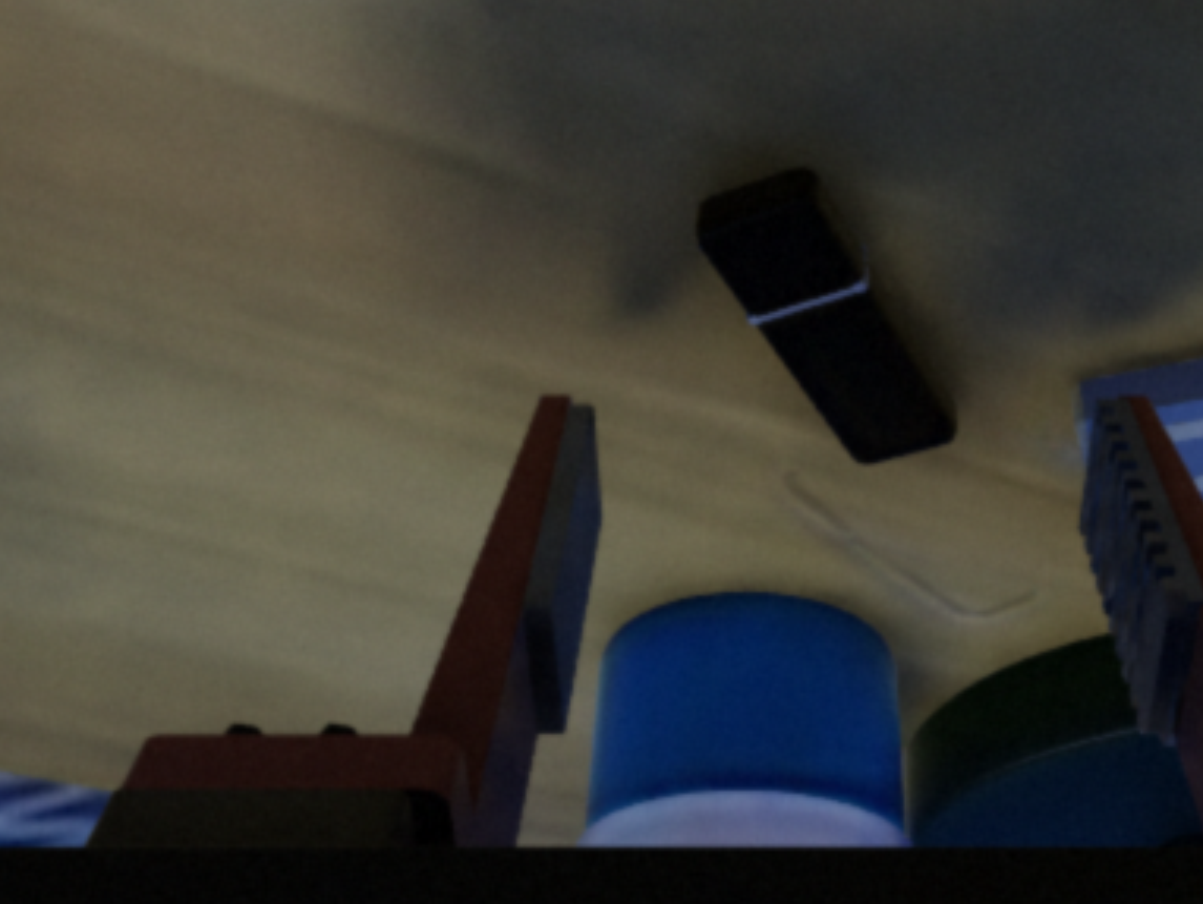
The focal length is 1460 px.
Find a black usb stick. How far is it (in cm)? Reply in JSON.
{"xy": [798, 225], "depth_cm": 19.0}
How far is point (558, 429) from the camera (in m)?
0.177
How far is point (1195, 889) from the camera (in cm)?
10.2
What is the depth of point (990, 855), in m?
0.105
